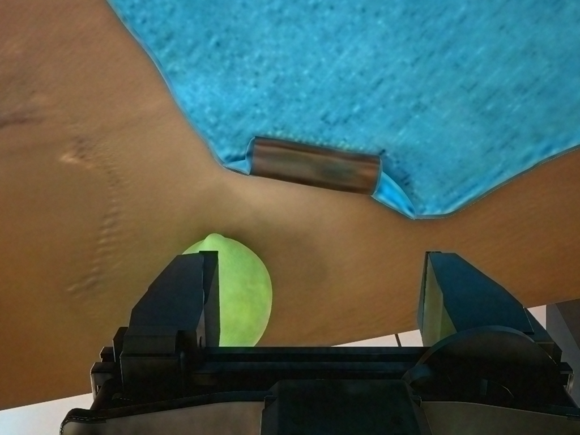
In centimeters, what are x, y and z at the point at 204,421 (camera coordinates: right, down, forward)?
(-1.5, 3.6, 10.6)

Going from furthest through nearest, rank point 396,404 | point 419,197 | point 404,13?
point 419,197 > point 404,13 > point 396,404

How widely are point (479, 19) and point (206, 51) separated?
9.2 centimetres

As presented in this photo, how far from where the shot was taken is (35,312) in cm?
28.4

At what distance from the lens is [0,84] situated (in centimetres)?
21.3

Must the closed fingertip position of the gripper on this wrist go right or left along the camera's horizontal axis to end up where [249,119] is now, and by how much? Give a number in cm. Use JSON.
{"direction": "left", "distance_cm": 2.4}

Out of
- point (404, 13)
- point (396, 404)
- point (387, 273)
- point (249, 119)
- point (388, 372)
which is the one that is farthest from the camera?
point (387, 273)

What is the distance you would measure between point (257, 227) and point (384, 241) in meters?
0.056

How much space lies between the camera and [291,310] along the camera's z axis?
0.945ft

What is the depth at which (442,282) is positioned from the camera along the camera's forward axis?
0.141 meters

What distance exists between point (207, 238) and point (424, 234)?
3.76 inches

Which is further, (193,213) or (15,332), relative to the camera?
(15,332)

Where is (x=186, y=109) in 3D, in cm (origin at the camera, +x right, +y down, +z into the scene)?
(-3.7, -3.9, 21.8)

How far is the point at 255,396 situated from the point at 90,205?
0.535ft

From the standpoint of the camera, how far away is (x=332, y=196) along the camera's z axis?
248 mm

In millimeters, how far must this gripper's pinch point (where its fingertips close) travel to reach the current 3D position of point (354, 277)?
108

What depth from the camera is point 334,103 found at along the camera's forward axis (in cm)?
21.9

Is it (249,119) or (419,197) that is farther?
(419,197)

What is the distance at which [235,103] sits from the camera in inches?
8.58

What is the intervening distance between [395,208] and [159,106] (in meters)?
0.100

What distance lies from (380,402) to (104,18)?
0.157m

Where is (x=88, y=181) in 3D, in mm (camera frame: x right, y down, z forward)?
(-80, -14, 239)

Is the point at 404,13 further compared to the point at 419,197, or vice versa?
the point at 419,197

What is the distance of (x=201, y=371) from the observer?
0.405 ft

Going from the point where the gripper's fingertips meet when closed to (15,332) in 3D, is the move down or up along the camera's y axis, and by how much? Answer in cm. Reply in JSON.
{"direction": "down", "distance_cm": 3.5}

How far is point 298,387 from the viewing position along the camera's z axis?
0.107 metres

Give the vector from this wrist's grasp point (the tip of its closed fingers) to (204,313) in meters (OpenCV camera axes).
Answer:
(-0.028, 0.001, -0.035)
